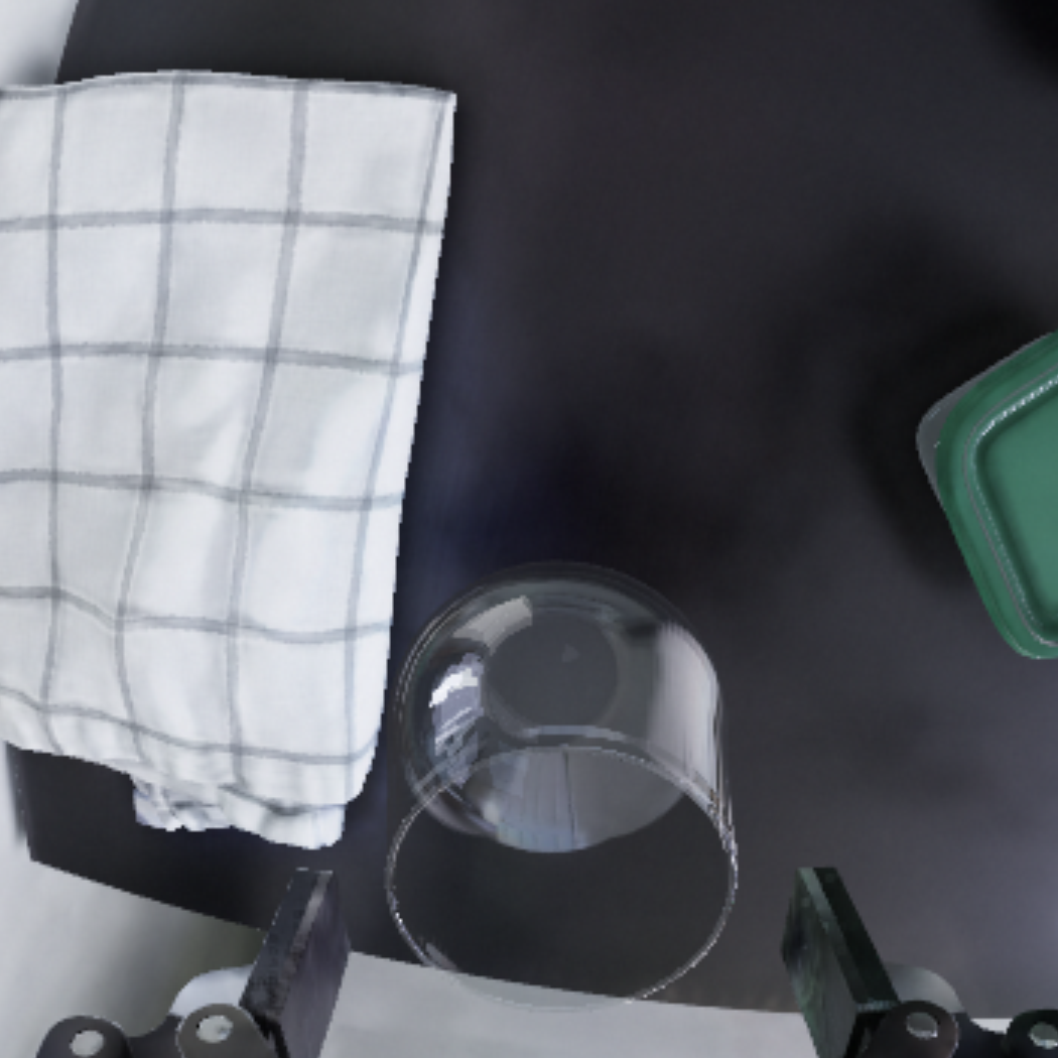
What's the as-the-crow-flies distance from the white checked towel at 146,385 to the clear drinking glass at 612,726?
A: 23.9 cm B: 16.5 cm C: 34.6 cm D: 50.1 cm
Answer:
B
Planning a pinch grasp on the clear drinking glass: how wide is it?
A: 6.9 cm B: 3.2 cm C: 1.5 cm D: 0.7 cm
Answer:
A
i need the depth for the clear drinking glass
A: 6.7 cm B: 67.1 cm C: 14.4 cm D: 31.1 cm
Answer:
C
How long do you think the clear drinking glass is?
A: 10.5 cm B: 24.8 cm C: 16.1 cm
Answer:
A
